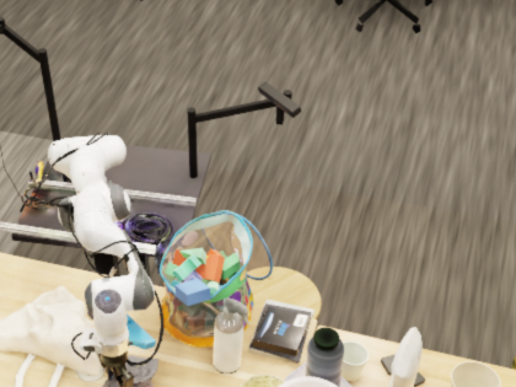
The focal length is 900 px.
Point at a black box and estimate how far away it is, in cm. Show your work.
Position in the image: (279, 331)
Edges: (258, 325), (304, 336)
Apparent size = √((304 - 258)² + (336 - 325)²) = 47 px
Physical size ≈ 14.0 cm
Distance from the camera = focal length · physical size / apparent size = 900 · 14.0 / 47 = 268.1 cm
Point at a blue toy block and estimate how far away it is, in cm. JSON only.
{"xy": [193, 294], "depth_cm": 246.3}
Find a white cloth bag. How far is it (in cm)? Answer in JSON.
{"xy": [50, 339], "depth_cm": 260.1}
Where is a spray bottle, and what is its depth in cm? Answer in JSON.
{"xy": [224, 331], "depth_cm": 249.6}
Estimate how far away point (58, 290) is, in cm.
278.4
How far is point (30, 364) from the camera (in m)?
2.656
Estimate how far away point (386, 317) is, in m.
4.099
